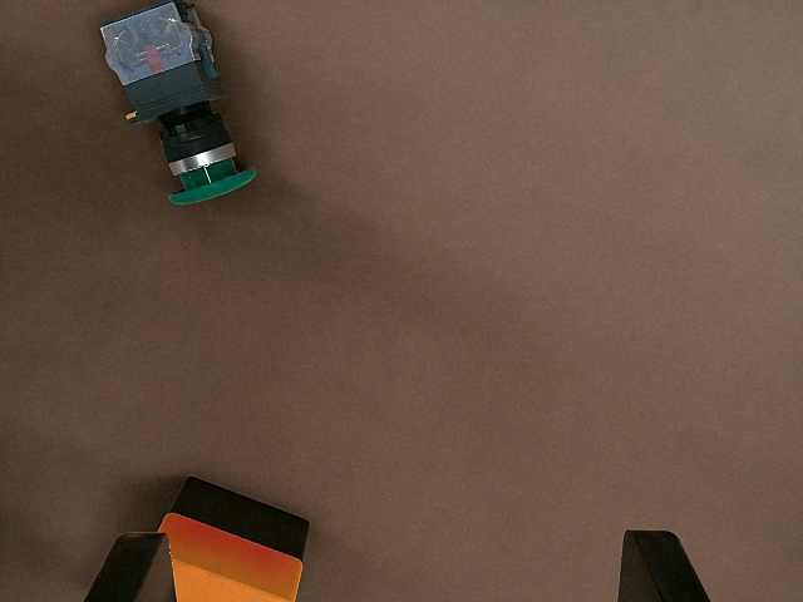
Say whether I should move up or down, in my camera's view, to point at the green button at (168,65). Direction: up.
what's the forward distance to the green button from the fingertips along the gripper's pointing direction Approx. 217 millimeters.
whats the distance to the surface at (389,445) from the gripper fingers roughly 275 millimeters
from the fingertips, is the surface at (294,327) under 500 millimeters away
Reply YES or NO. YES
In a straight line, how far is the surface at (200,311) from the fingertips? I estimate 270 millimeters.
To get my fingers lined up with the green button, which way and how far do I move sideways? Approximately 94 millimeters to the left.
